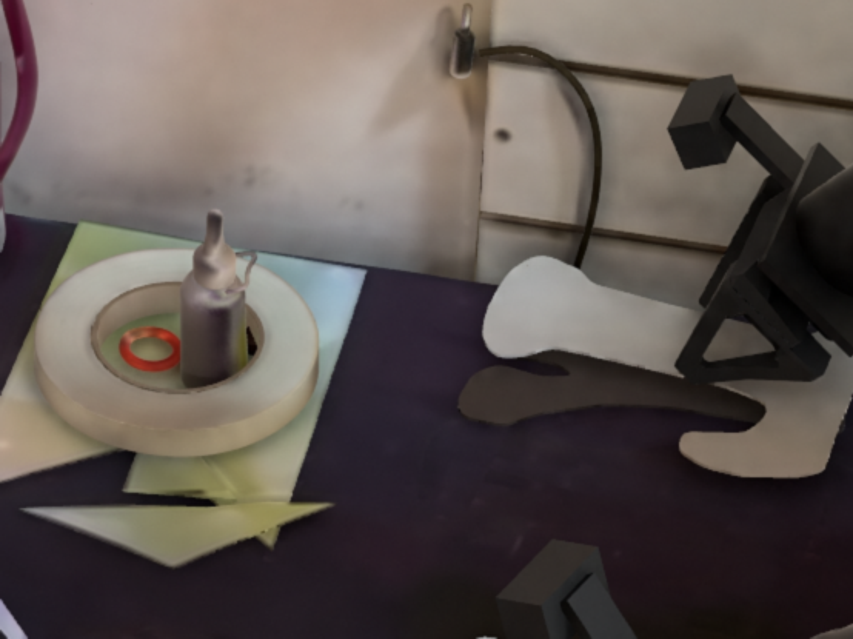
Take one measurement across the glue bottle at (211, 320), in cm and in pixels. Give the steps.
True size ≈ 3.2 cm
Opposite edges: (180, 320), (245, 320)
Size in the image = 245 − 180 = 65 px
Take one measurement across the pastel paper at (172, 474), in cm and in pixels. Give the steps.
True size ≈ 4.4 cm
Opposite edges: (129, 471), (219, 479)
Size in the image = √((219 − 129)² + (479 − 471)²) = 90 px
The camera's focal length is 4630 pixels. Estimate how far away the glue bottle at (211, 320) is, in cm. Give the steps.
Depth = focal length × true size ÷ size in the image = 4630 × 3.2 ÷ 65 = 227.9 cm
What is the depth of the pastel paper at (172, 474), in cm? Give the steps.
Depth = focal length × true size ÷ size in the image = 4630 × 4.4 ÷ 90 = 226.4 cm
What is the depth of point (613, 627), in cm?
182.1
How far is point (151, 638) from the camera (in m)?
2.139
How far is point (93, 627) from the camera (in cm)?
214.2
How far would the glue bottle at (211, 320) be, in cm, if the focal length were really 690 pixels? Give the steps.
Depth = focal length × true size ÷ size in the image = 690 × 3.2 ÷ 65 = 34.0 cm
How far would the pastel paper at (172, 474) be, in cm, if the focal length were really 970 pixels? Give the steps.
Depth = focal length × true size ÷ size in the image = 970 × 4.4 ÷ 90 = 47.4 cm
